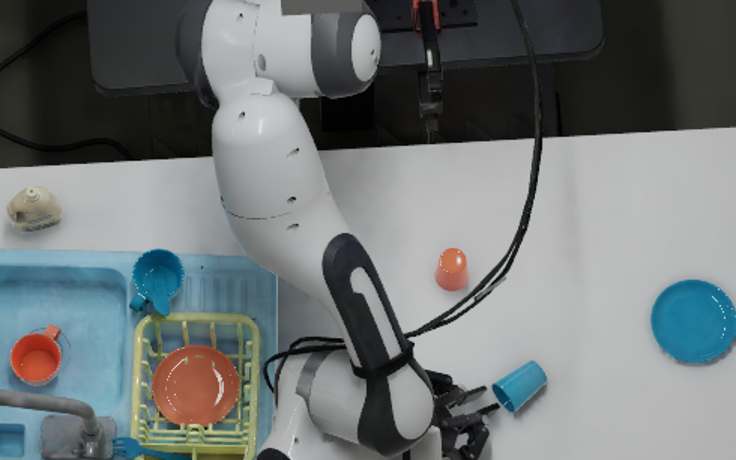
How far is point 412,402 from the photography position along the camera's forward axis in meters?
3.83

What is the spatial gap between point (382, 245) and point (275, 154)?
0.55 m

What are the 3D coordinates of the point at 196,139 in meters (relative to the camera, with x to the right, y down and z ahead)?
(-0.223, -0.118, 4.757)

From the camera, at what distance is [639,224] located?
13.900 ft

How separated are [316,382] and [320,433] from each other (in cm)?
6.4

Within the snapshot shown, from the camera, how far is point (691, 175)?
425.5 centimetres

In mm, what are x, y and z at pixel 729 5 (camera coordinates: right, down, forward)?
(495, -308, 5022)

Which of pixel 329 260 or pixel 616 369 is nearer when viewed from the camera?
pixel 329 260

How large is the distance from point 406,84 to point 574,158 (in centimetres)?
56.2

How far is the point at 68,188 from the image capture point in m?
4.25

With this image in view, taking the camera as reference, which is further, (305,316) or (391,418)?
(305,316)

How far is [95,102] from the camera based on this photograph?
4.98 metres

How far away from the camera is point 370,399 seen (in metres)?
3.82

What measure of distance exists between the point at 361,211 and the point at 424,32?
0.762ft

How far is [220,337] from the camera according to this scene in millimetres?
4144

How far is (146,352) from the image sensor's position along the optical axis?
4.14m
